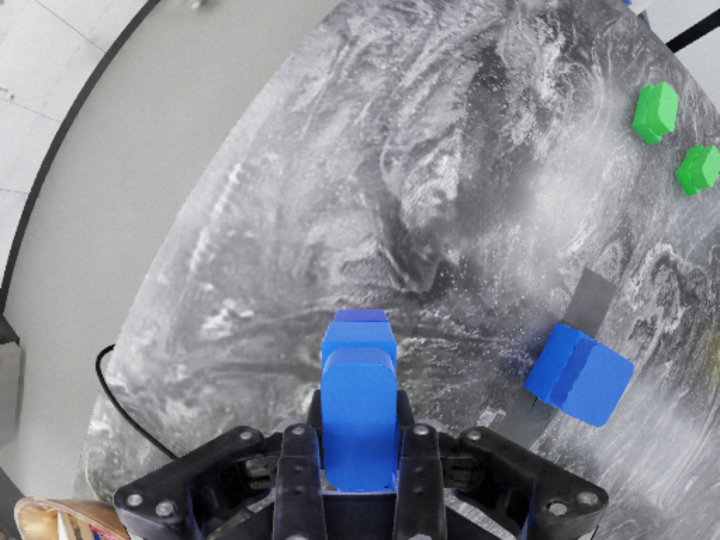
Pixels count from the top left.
**Question:** I'd like the distance from the camera to the spot at 218,450. Answer in a sentence.
**Answer:** In this image, the depth of the spot at 218,450 is roughly 9.3 cm.

**Question:** I'm trying to tell which is farther from the camera, the blue building block at 353,450 or the green block at 653,103. Answer in a sentence.
**Answer:** Ranking the blue building block at 353,450 and the green block at 653,103 by depth, the farther comes out as the green block.

**Question:** whats closer to the camera the spot at 183,23 or the spot at 505,132
Answer in a sentence.
**Answer:** When the spot at 183,23 and the spot at 505,132 are compared by distance to the camera, the closer is the spot at 505,132.

**Question:** depth from camera for the spot at 702,176
Answer in a sentence.
**Answer:** The depth at the spot at 702,176 is 22.1 cm.

**Question:** Camera-to-spot at 634,96 range? Answer in a sentence.
**Answer:** The depth of the spot at 634,96 is 25.2 cm.

**Question:** Depth to the spot at 274,210, please. Answer in a sentence.
**Answer:** From the lens, the spot at 274,210 is about 25.9 cm away.

**Question:** Camera distance of the spot at 339,221? Answer in a sentence.
**Answer:** Along the camera's viewing axis, the spot at 339,221 is 25.9 cm out.

